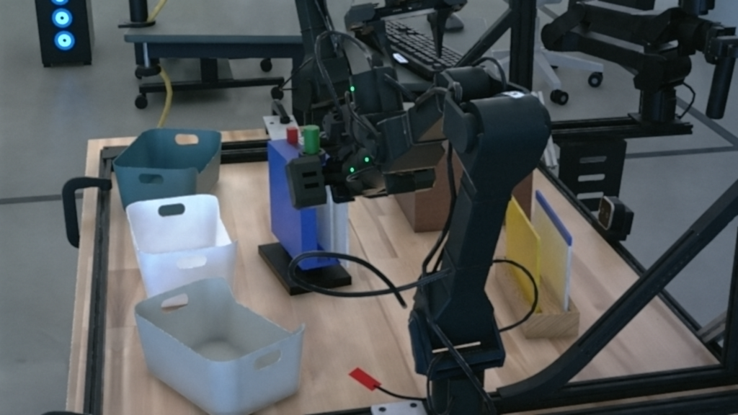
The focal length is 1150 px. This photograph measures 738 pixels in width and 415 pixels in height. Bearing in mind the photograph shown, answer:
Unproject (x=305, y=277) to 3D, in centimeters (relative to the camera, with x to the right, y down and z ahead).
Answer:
(-8.6, 9.6, 157.9)

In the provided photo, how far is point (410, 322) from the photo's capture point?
1204mm

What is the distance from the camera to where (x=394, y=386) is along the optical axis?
1343 mm

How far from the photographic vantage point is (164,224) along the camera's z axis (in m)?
1.67

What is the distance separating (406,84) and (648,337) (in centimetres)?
103.4

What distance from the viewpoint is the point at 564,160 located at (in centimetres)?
212.1

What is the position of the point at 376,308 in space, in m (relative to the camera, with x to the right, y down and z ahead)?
(0.010, 0.134, 1.524)

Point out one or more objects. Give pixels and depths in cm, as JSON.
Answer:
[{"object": "green cylinder", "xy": [312, 138], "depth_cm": 151.8}, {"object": "grey bin", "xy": [265, 364], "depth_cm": 138.3}]

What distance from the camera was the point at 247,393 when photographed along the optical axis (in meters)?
1.27

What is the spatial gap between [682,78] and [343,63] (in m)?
0.64

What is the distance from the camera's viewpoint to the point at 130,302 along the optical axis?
5.067ft

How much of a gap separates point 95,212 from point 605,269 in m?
0.80

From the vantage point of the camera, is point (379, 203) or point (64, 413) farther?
point (379, 203)

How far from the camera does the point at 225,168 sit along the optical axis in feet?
6.62

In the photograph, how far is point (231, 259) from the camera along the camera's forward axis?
152.7 cm

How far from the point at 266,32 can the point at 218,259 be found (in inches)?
37.17

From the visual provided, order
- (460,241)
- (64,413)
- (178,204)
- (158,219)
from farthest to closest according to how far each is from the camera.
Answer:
(178,204), (158,219), (64,413), (460,241)

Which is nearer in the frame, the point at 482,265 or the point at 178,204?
the point at 482,265
